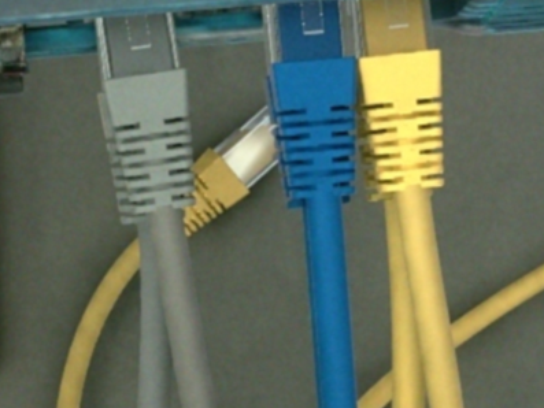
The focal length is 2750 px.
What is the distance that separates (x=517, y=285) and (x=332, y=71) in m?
0.289

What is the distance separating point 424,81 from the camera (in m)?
0.442

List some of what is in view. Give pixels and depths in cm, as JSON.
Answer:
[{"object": "grey cables", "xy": [187, 315], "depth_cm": 44.2}, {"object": "blue cable plug", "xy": [315, 82], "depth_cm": 43.9}, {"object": "yellow cables", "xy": [447, 373], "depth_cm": 45.0}, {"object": "blue cables", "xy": [326, 281], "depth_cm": 44.1}, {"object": "grey cable plug", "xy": [154, 86], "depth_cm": 43.7}, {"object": "yellow cable plug", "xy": [389, 80], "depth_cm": 44.1}]

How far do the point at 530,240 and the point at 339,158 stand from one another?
280mm

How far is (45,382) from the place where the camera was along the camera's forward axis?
0.715 metres

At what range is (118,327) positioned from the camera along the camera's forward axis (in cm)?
71.8

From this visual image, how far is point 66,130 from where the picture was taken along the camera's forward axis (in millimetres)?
725

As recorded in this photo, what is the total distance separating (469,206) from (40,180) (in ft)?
0.372

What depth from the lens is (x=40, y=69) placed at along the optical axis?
72.8 cm

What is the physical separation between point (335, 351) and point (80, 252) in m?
0.284

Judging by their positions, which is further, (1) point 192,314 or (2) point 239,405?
(2) point 239,405

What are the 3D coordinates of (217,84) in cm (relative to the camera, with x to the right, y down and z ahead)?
(-1.5, -3.2, 72.9)

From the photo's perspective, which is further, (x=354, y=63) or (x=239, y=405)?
(x=239, y=405)

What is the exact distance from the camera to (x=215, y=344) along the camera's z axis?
71.8 cm

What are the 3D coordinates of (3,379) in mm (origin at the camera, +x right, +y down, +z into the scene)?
(-70, 46, 714)

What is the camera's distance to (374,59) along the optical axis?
441 mm

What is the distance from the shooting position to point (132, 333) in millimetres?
718
